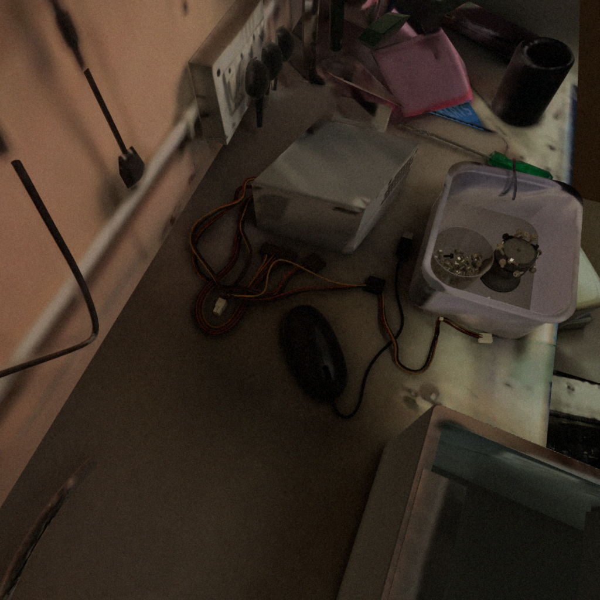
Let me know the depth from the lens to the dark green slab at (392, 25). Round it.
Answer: approximately 53 cm
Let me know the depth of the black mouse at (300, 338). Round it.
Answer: approximately 42 cm
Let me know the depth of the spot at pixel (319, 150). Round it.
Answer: approximately 47 cm
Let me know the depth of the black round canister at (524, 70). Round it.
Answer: approximately 56 cm
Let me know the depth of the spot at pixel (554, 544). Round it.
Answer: approximately 36 cm
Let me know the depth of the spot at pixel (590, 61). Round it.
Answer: approximately 120 cm
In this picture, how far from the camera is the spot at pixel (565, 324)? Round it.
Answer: approximately 129 cm
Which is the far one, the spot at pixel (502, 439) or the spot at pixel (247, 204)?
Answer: the spot at pixel (247, 204)
